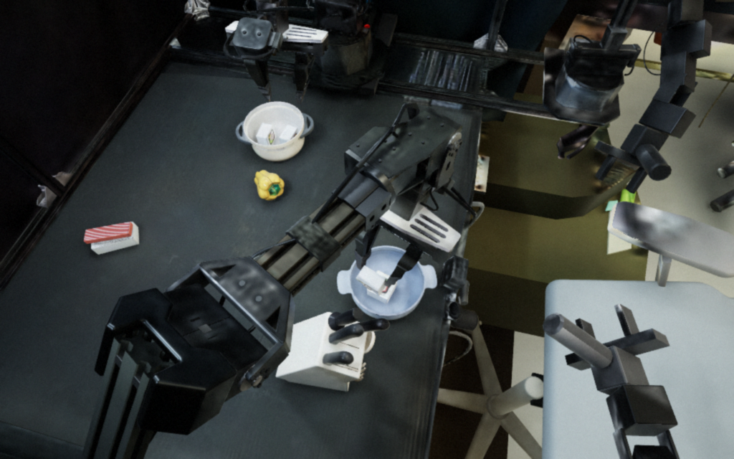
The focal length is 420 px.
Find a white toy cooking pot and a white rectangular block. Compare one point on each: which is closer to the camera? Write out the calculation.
White toy cooking pot: at (286, 115), depth ≈ 86.4 cm
White rectangular block: at (379, 281), depth ≈ 57.6 cm
Comparison: 57.6 < 86.4
Answer: white rectangular block
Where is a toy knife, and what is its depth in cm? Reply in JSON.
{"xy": [330, 358], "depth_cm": 48.5}
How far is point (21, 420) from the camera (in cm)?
59.9
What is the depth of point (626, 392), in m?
0.397
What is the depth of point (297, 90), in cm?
68.5
